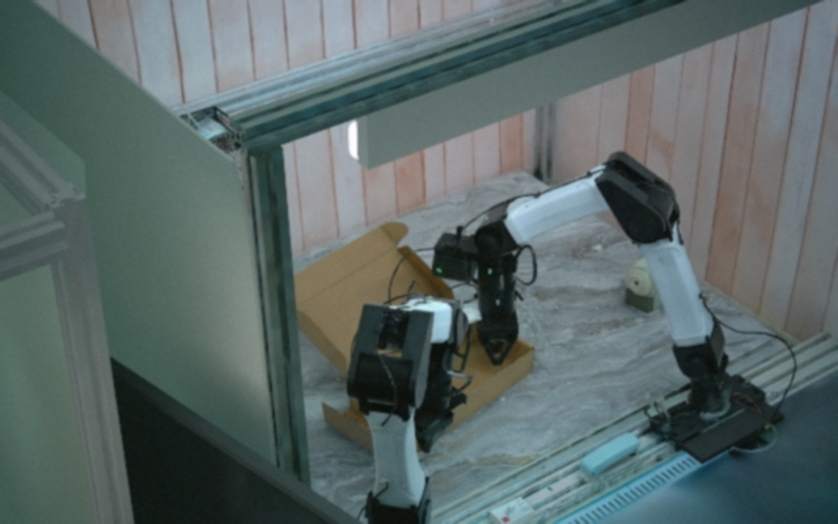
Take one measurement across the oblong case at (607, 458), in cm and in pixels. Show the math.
Actual size ≈ 10.5 cm
Opposite edges: (580, 472), (640, 442)
Size in the image = sqrt((640 - 580)^2 + (472 - 442)^2) = 67 px
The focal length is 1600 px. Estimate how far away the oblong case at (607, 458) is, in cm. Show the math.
Depth = focal length * actual size / size in the image = 1600 * 10.5 / 67 = 250.7 cm
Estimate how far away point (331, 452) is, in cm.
251.5
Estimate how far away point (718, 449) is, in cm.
249.6
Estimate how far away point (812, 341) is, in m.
2.745
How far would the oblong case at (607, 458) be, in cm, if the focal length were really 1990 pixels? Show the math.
Depth = focal length * actual size / size in the image = 1990 * 10.5 / 67 = 311.9 cm
